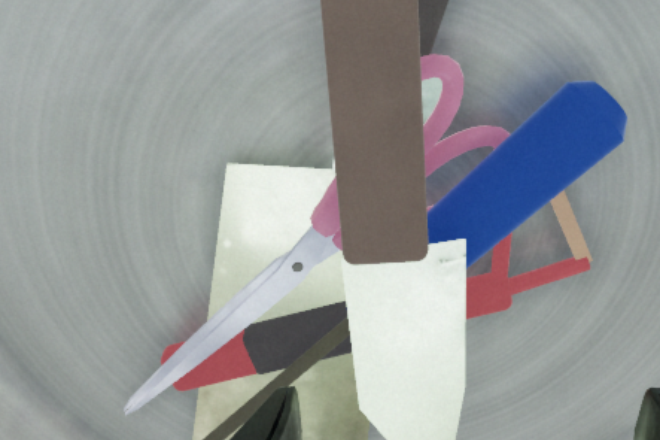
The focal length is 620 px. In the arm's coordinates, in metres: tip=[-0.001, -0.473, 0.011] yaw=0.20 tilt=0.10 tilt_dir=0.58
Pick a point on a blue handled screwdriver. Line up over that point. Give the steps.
Blue handled screwdriver: pixel (501, 202)
Spot straight below the gripper: (407, 195)
Offset right in the picture ≈ 0.034 m
Offset up in the picture ≈ -0.010 m
Picture right, in the arm's axes = (cos(yaw), sin(yaw)) = (cos(0.20), sin(0.20)) = (0.980, 0.199)
Picture up, in the arm's axes = (-sin(yaw), cos(yaw)) = (-0.199, 0.980)
Move = offset right * picture right + offset up * picture up = 0.034 * (0.980, 0.199) + (-0.010) * (-0.199, 0.980) = (0.035, -0.003) m
Goal = tip + move = (-0.001, -0.473) + (0.035, -0.003) = (0.034, -0.476) m
Distance to move = sqrt(0.035^2 + (-0.003)^2) = 0.035 m
Lined up to begin with (within 0.02 m)? 0.035 >= 0.02, so no
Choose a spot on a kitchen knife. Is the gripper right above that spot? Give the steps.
Kitchen knife: pixel (386, 155)
Spot straight below the gripper: (407, 195)
Offset right in the picture ≈ -0.006 m
Offset up in the picture ≈ 0.012 m
Picture right, in the arm's axes = (cos(yaw), sin(yaw)) = (cos(0.20), sin(0.20)) = (0.980, 0.199)
Picture up, in the arm's axes = (-sin(yaw), cos(yaw)) = (-0.199, 0.980)
Move = offset right * picture right + offset up * picture up = -0.006 * (0.980, 0.199) + 0.012 * (-0.199, 0.980) = (-0.008, 0.011) m
Goal = tip + move = (-0.001, -0.473) + (-0.008, 0.011) = (-0.009, -0.462) m
Distance to move = sqrt((-0.008)^2 + 0.011^2) = 0.014 m
Lined up (within 0.02 m)? 0.014 < 0.02, so yes
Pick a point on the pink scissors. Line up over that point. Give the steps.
Pink scissors: pixel (325, 245)
Spot straight below the gripper: (407, 195)
Offset right in the picture ≈ -0.027 m
Offset up in the picture ≈ -0.032 m
Picture right, in the arm's axes = (cos(yaw), sin(yaw)) = (cos(0.20), sin(0.20)) = (0.980, 0.199)
Picture up, in the arm's axes = (-sin(yaw), cos(yaw)) = (-0.199, 0.980)
Move = offset right * picture right + offset up * picture up = -0.027 * (0.980, 0.199) + (-0.032) * (-0.199, 0.980) = (-0.020, -0.037) m
Goal = tip + move = (-0.001, -0.473) + (-0.020, -0.037) = (-0.021, -0.510) m
Distance to move = sqrt((-0.020)^2 + (-0.037)^2) = 0.042 m
Lined up to begin with (within 0.02 m)? 0.042 >= 0.02, so no
